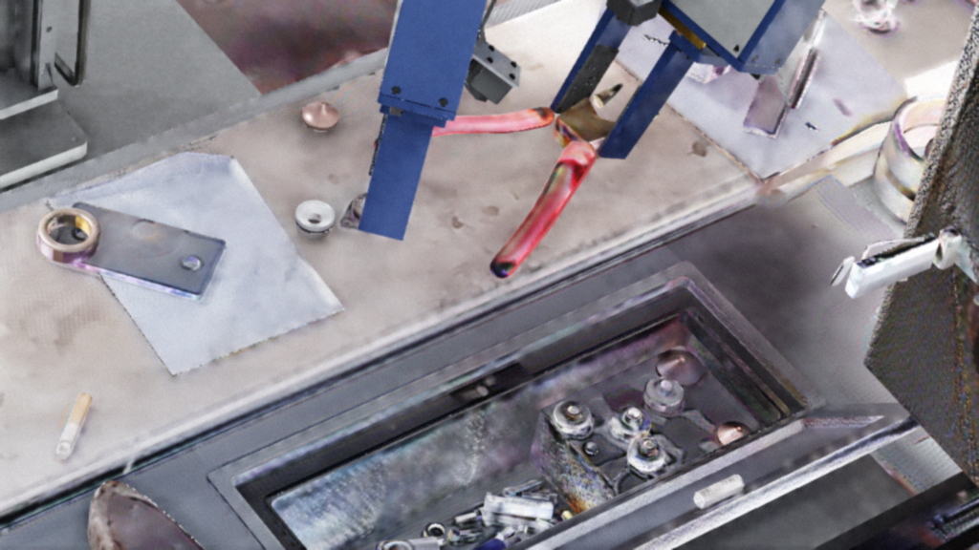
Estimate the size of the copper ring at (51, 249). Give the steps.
True span ≈ 3.9 cm
Edges: (37, 235), (100, 235)
Span in the image = 100 − 37 = 63 px
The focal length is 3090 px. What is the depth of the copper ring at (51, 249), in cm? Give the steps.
Depth = focal length × true span / span in the image = 3090 × 3.9 / 63 = 191.3 cm
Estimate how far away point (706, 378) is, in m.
2.020
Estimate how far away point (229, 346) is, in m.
1.892
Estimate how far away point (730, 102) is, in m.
2.117
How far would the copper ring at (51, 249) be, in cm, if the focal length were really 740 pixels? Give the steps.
Depth = focal length × true span / span in the image = 740 × 3.9 / 63 = 45.8 cm
